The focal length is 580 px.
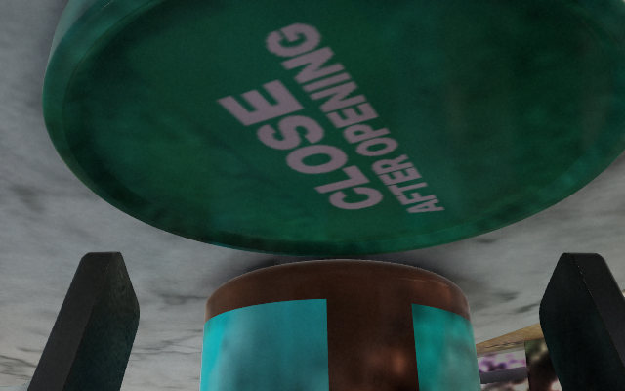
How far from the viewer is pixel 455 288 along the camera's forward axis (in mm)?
159

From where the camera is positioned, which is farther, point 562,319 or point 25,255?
point 25,255

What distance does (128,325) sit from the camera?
0.379 feet

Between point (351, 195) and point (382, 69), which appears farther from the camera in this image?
point (351, 195)

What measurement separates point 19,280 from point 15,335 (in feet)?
0.26

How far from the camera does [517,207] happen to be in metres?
0.11

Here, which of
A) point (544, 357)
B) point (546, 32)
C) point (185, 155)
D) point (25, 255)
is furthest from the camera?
point (544, 357)

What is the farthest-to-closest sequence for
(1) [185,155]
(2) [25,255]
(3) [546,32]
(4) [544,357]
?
(4) [544,357], (2) [25,255], (1) [185,155], (3) [546,32]

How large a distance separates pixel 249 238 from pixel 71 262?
0.196 feet

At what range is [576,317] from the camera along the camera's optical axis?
0.10 metres

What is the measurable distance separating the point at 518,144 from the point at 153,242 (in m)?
0.09

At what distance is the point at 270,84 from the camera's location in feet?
0.25

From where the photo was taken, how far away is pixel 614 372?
0.09 metres

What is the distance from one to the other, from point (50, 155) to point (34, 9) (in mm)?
38

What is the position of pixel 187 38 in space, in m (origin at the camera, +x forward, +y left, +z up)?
(0.067, 0.015, 0.018)

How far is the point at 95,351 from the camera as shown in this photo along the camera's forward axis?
0.10 meters

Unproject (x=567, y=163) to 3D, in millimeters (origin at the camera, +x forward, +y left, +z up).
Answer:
(95, -42, 5)

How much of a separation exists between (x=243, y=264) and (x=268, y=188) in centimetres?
5.8

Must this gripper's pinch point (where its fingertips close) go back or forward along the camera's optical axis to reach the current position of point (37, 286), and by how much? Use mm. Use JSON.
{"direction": "forward", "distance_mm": 46}

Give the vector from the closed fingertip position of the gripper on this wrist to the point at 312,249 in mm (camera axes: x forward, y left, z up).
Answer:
(1, 6, -3)

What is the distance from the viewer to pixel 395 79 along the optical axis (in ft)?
0.24

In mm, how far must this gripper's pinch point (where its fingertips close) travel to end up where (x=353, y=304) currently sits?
24

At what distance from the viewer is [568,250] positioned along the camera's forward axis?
0.489 ft

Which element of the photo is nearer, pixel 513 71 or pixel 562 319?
pixel 513 71

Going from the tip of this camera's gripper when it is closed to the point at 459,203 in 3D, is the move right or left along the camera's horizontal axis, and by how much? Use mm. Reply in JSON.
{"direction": "right", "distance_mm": 22}

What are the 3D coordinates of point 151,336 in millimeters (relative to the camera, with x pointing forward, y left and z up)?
(235, 65, -57)

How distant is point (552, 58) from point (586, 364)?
58mm
